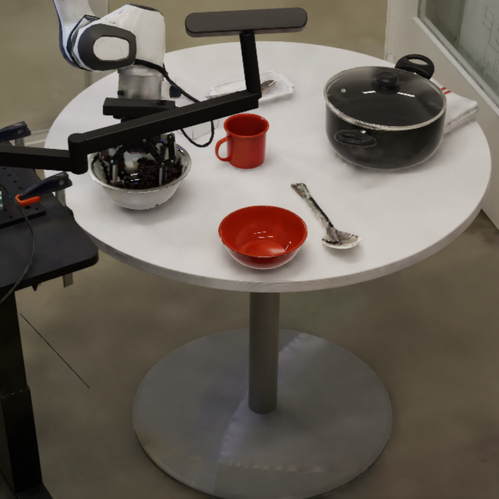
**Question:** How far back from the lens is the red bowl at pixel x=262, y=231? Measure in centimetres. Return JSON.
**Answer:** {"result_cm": 289}

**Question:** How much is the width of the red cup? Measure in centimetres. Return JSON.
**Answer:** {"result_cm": 9}

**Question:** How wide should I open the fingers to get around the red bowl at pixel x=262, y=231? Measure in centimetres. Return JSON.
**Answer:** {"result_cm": 16}

